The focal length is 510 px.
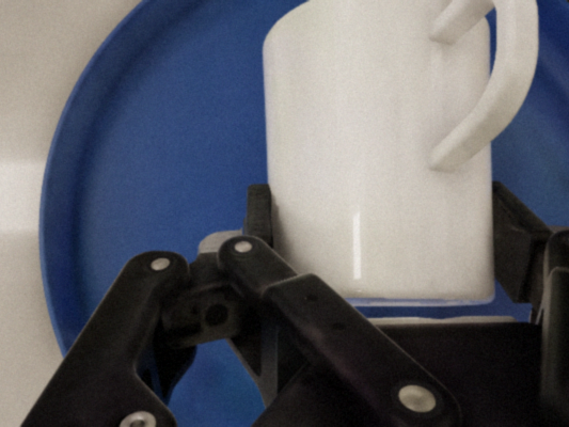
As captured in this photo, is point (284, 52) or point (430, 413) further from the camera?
point (284, 52)

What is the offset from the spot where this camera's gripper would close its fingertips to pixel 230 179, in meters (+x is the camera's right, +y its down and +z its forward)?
(-0.051, -0.009, 0.044)

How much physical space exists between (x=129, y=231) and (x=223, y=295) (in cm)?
10.9

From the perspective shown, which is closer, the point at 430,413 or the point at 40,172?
the point at 430,413

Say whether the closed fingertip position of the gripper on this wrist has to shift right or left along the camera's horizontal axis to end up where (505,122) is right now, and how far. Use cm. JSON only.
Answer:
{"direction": "right", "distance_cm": 2.0}

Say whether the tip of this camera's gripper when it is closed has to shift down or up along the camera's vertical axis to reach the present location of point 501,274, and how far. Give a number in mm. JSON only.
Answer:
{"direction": "down", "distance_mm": 22}

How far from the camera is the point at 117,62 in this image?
0.213m

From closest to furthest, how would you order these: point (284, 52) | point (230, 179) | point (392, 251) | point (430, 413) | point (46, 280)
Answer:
point (430, 413) < point (392, 251) < point (284, 52) < point (46, 280) < point (230, 179)

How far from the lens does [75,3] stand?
0.227m

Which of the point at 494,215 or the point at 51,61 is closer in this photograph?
the point at 494,215

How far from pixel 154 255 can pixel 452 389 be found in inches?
2.68

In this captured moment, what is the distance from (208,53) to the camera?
0.222 meters

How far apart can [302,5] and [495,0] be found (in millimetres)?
54

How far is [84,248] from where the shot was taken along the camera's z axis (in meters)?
0.211

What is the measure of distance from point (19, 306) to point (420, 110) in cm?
17.7

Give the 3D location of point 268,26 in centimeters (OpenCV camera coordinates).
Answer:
(-0.7, -8.2, 22.4)

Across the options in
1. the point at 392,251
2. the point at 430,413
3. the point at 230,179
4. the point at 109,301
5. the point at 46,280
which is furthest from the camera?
the point at 230,179

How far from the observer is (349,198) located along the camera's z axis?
129 millimetres

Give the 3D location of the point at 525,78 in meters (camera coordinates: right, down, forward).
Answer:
(0.050, -0.028, 0.107)

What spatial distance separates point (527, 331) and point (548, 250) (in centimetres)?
3.2

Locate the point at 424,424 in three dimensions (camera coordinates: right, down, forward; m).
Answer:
(0.019, 0.028, 0.068)

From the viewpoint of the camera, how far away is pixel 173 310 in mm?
113

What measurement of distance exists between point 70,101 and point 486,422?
186 millimetres

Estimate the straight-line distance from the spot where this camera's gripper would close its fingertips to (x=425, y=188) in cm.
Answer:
4.4

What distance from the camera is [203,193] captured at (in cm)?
21.5

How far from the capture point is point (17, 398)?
206 mm

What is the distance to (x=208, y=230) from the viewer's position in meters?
0.213
